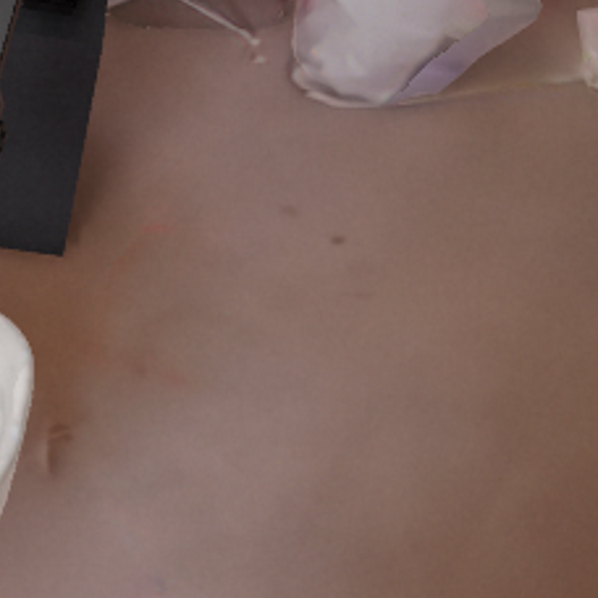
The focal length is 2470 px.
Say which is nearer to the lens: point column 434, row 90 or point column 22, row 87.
Point column 22, row 87.
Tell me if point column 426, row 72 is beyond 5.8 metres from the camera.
No.
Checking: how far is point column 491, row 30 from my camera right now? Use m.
~3.47 metres.
